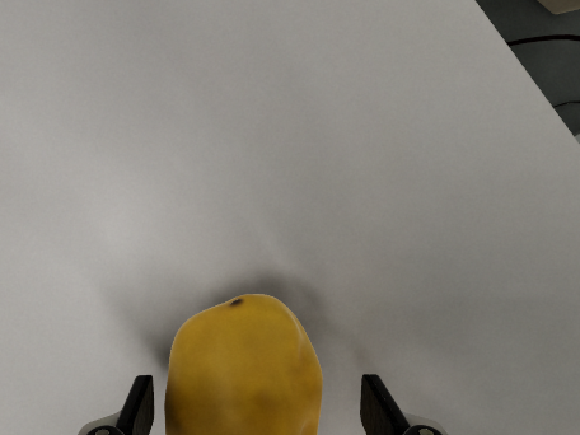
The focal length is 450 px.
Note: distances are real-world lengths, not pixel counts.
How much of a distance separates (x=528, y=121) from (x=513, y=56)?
0.095ft

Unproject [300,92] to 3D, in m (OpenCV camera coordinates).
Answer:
(0.004, -0.054, 0.201)

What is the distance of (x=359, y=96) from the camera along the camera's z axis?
20.5cm

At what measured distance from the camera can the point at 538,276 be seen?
22.8 centimetres

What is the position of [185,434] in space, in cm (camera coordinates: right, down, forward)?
(-3.9, 8.1, 16.3)

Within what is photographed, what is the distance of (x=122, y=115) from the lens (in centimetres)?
19.1

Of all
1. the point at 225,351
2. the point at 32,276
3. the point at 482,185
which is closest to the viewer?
the point at 225,351

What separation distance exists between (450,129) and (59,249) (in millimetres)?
184

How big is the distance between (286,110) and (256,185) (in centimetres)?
3.5

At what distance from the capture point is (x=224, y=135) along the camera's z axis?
19.9 centimetres

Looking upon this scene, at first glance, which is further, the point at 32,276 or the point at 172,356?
the point at 32,276

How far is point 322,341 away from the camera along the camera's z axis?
21.8 cm

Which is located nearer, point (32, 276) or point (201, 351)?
point (201, 351)

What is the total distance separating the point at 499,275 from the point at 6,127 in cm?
23.3

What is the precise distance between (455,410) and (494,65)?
16.2 cm

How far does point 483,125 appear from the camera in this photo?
0.21 meters

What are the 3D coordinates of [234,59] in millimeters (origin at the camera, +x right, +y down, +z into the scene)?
(-25, -68, 195)

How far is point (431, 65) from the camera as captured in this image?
208mm

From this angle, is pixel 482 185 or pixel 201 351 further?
pixel 482 185

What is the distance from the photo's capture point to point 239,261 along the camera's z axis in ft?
0.68

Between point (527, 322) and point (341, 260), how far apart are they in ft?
0.31

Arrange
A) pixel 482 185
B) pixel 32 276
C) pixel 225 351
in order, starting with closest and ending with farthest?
pixel 225 351
pixel 32 276
pixel 482 185

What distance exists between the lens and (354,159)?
0.684ft
